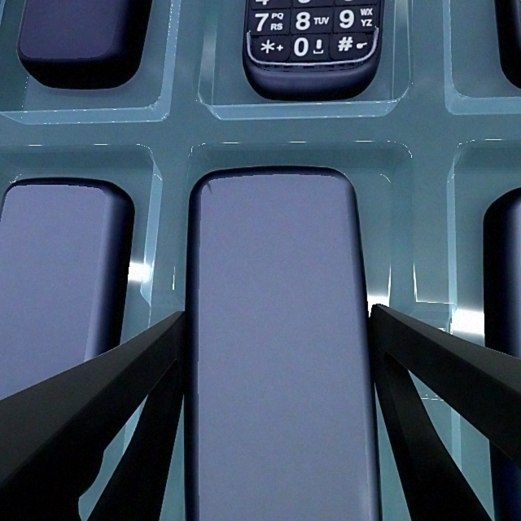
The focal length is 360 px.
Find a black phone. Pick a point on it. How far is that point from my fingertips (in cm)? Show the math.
Where the fingertips would meet: at (277, 326), depth ≈ 10.8 cm
Black phone: at (309, 337), depth ≈ 9.9 cm
Ahead = object depth - fingertip depth = 9.9 - 10.8 = -0.9 cm
Right of the fingertips ≈ 0.8 cm
Down from the fingertips ≈ 0.2 cm
Straight-line distance = √(ahead² + right² + down²) = √((-0.9)² + 0.8² + 0.2²) = 1.2 cm
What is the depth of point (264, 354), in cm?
9.8
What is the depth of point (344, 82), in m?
0.132
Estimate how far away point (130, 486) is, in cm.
7.9
